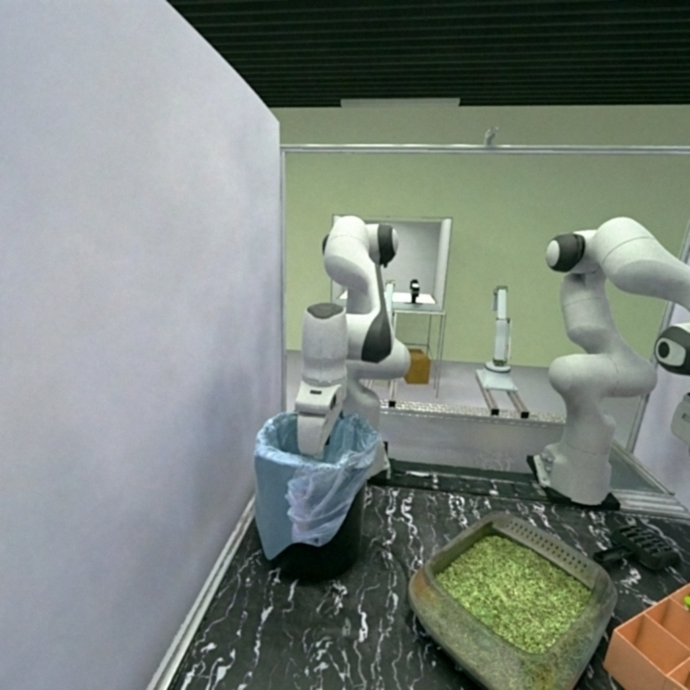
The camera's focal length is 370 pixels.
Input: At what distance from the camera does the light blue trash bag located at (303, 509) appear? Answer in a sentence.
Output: The distance between the lens and the light blue trash bag located at (303, 509) is 68.1 centimetres.
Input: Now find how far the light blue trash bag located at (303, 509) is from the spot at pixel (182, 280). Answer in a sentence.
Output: The 3D distance between the spot at pixel (182, 280) and the light blue trash bag located at (303, 509) comes to 46.4 centimetres.
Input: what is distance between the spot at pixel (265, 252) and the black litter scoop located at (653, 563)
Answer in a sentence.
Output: Taking depth into account, the spot at pixel (265, 252) and the black litter scoop located at (653, 563) are 118.0 centimetres apart.
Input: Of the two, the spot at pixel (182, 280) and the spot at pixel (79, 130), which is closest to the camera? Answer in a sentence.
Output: Of the two, the spot at pixel (182, 280) and the spot at pixel (79, 130), the one nearest the camera is the spot at pixel (79, 130).
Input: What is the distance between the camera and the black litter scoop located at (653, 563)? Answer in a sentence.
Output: In this image, the depth of the black litter scoop located at (653, 563) is roughly 79.3 centimetres.
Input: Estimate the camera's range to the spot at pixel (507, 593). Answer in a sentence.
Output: The camera depth at the spot at pixel (507, 593) is 72.4 centimetres.
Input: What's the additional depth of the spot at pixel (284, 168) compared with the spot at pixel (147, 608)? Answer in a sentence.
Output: The offset in depth of the spot at pixel (284, 168) relative to the spot at pixel (147, 608) is 55.0 centimetres.
